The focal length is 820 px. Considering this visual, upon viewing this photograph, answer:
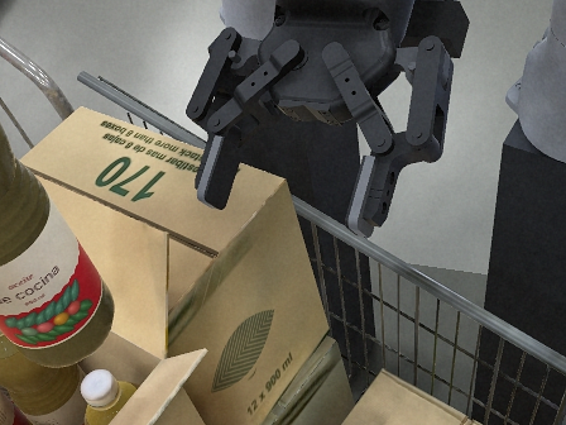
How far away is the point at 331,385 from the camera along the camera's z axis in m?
1.06

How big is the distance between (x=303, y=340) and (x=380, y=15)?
617mm

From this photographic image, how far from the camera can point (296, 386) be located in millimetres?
999

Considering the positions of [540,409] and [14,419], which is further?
[540,409]

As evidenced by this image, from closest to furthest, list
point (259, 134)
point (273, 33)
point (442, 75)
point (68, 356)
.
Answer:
point (442, 75)
point (273, 33)
point (68, 356)
point (259, 134)

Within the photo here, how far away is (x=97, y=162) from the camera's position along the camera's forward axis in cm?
92.6

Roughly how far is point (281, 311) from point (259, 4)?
15.05 inches

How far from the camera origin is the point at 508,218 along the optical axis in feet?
3.39

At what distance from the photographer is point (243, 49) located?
47.6 cm

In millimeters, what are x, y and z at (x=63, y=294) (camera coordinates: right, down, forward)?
(-144, 54, 533)

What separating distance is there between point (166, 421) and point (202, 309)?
0.373 feet

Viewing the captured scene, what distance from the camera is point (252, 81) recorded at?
17.70 inches

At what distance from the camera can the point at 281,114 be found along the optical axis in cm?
47.1

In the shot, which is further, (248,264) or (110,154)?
(110,154)

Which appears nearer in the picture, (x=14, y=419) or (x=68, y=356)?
(x=68, y=356)

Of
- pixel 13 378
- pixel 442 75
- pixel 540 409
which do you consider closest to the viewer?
pixel 442 75

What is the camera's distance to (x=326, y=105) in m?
0.43

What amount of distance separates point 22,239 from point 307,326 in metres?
0.55

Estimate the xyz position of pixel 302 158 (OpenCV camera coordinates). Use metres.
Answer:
(0.028, -0.078, 1.189)

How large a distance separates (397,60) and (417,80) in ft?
0.08

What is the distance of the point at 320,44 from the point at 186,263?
38.9 cm

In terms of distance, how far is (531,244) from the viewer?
1.05 meters

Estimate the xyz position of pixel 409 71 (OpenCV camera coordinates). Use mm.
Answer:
(65, -72, 417)
